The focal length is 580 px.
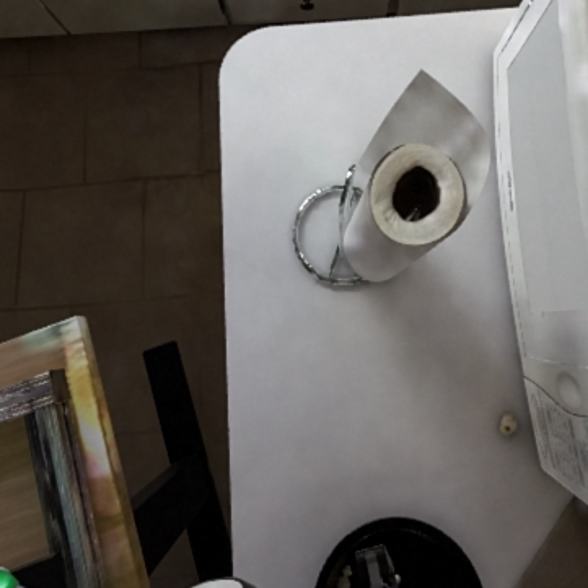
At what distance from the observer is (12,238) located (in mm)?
1572

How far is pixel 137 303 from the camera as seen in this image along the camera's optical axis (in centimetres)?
153.9

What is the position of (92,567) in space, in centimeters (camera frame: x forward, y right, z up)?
(73.3, -21.6, -28.3)

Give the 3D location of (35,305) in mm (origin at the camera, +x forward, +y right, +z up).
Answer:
(1558, -649, -7)

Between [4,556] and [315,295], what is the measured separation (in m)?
0.458

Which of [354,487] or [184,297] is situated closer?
[354,487]

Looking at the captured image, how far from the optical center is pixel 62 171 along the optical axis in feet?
5.156

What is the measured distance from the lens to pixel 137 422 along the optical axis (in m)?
1.525

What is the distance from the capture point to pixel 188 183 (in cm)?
154.5

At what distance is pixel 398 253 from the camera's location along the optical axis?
1.645 ft

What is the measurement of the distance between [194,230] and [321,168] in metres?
0.828

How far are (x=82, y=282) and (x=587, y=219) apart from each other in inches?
52.48

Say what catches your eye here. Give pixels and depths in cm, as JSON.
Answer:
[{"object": "metal wire stand", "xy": [316, 274], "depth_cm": 75.0}, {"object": "paper towel roll", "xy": [427, 166], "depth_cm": 46.7}]

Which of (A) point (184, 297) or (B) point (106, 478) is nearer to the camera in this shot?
(B) point (106, 478)

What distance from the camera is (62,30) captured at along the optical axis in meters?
1.493

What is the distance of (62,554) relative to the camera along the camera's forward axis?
28.65 inches

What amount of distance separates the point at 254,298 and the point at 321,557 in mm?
301
